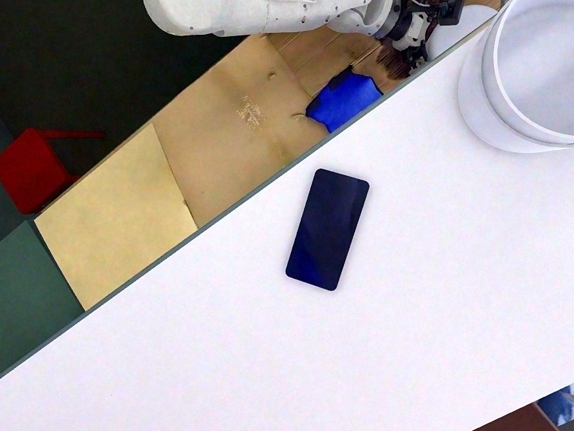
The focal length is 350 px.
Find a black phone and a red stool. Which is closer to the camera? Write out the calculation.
Black phone: at (327, 196), depth ≈ 45.9 cm
Red stool: at (30, 159), depth ≈ 142.2 cm
Comparison: 45.9 < 142.2
Answer: black phone
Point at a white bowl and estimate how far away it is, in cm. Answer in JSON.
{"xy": [472, 108], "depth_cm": 38.6}
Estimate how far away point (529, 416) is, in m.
0.701
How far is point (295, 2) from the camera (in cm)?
55.8
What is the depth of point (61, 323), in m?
1.095
